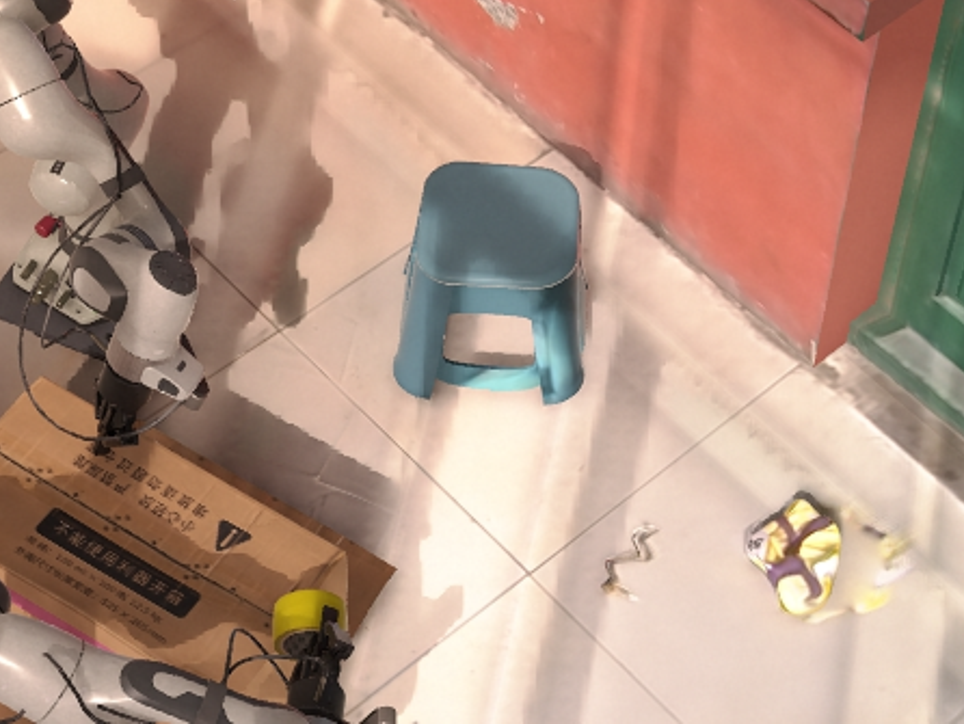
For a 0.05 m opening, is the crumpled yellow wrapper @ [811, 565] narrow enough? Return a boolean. false
